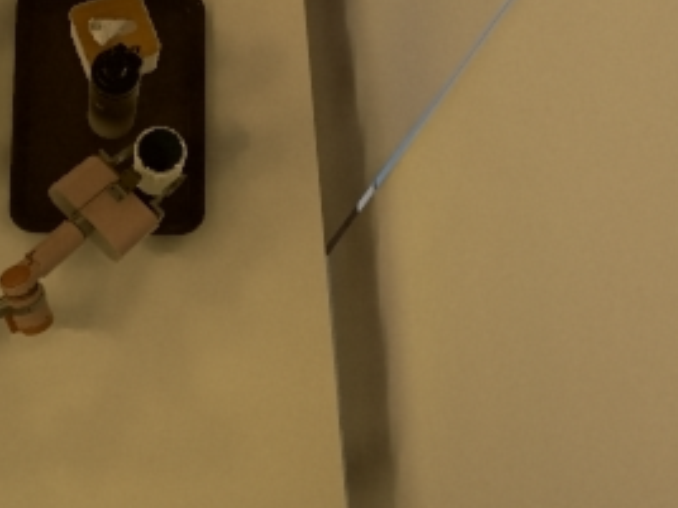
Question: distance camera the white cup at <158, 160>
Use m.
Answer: 2.3

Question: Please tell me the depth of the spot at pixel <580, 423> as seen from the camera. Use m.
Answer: 1.5

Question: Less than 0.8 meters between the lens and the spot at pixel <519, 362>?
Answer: no

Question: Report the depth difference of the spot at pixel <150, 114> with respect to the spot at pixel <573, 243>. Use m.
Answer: 0.9

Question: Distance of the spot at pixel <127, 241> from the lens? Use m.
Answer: 2.2

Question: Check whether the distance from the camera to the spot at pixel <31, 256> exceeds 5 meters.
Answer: no

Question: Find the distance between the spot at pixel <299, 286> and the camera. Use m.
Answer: 2.4

